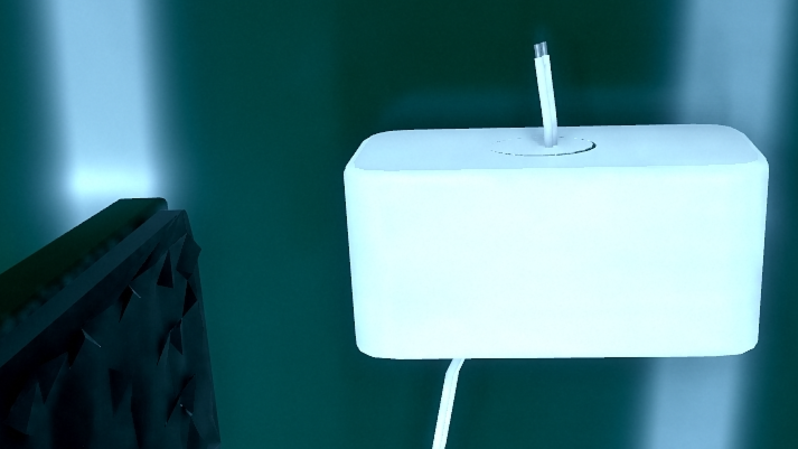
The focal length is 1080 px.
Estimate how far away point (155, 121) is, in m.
0.116
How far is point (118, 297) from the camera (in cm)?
7.2
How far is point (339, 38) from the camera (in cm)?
11.2
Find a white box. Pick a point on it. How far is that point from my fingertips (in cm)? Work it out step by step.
Where the fingertips would meet: at (581, 322), depth ≈ 9.0 cm
White box: at (659, 236), depth ≈ 9.6 cm
Forward = object depth − fingertip depth = 9.6 − 9.0 = 0.6 cm
Right of the fingertips ≈ 0.8 cm
Down from the fingertips ≈ -0.7 cm
Straight-line distance = √(forward² + right² + down²) = √(0.6² + 0.8² + (-0.7)²) = 1.2 cm
